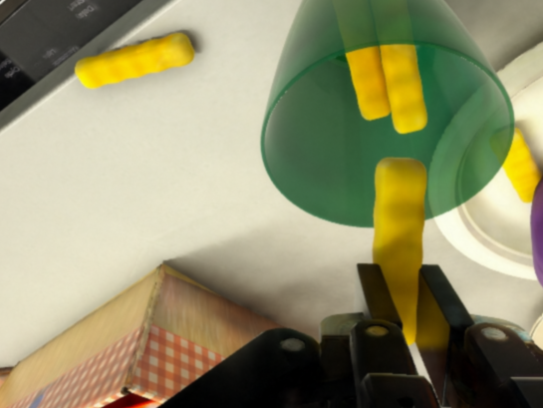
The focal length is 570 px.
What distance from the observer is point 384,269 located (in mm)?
163

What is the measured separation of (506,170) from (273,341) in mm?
207

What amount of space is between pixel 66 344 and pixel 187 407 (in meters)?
0.36

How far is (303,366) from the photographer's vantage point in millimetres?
113

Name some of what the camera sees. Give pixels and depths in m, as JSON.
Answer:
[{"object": "yellow stick", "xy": [401, 215], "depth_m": 0.159}]

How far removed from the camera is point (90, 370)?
0.35 meters

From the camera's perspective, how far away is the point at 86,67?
0.829ft

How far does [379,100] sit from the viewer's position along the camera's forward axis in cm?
22.5

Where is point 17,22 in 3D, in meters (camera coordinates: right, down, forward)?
(-0.141, -0.101, 0.320)

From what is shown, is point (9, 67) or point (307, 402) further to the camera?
point (9, 67)

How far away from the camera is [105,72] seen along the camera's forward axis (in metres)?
0.25

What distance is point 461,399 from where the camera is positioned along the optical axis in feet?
0.41

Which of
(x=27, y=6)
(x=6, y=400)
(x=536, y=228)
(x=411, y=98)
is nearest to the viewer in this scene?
(x=411, y=98)

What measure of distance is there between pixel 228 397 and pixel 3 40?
29.9cm

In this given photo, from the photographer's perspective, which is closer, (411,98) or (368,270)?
(368,270)

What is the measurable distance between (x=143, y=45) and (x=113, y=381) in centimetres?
17.7

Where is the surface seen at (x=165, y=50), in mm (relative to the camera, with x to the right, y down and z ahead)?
(-45, -65, 243)

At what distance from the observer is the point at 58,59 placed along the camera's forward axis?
336 millimetres
